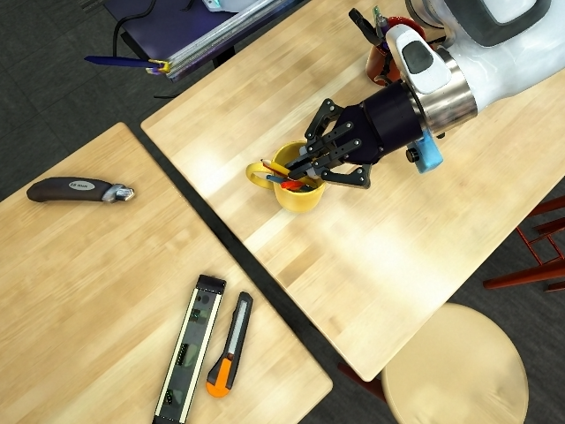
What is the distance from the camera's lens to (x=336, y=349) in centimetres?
49.0

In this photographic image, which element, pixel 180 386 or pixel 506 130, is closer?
pixel 180 386

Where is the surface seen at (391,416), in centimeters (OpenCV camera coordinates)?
(44.6, 83.5, 132.1)

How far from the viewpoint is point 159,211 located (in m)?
0.56

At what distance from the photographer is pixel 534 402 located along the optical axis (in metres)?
1.32

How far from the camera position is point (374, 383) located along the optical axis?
903 mm

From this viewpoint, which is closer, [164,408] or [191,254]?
[164,408]

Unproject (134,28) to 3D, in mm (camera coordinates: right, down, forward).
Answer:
(-363, -449, 792)

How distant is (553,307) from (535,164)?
125.0 centimetres

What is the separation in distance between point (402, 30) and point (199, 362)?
0.49 m

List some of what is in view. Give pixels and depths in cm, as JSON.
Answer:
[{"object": "long flat black bar", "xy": [191, 333], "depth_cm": 48.4}, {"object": "black scissors", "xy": [365, 26], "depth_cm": 48.0}, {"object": "utility knife", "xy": [242, 312], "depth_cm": 49.6}]

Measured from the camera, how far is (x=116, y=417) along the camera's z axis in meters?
0.47

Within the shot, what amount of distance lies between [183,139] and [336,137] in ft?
1.05

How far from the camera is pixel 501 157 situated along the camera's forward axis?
1.887 ft

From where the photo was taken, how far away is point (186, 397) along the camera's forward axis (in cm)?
45.7

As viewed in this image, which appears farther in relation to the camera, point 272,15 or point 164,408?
point 272,15

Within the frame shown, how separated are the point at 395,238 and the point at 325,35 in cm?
43.7

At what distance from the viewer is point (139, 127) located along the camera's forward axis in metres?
1.72
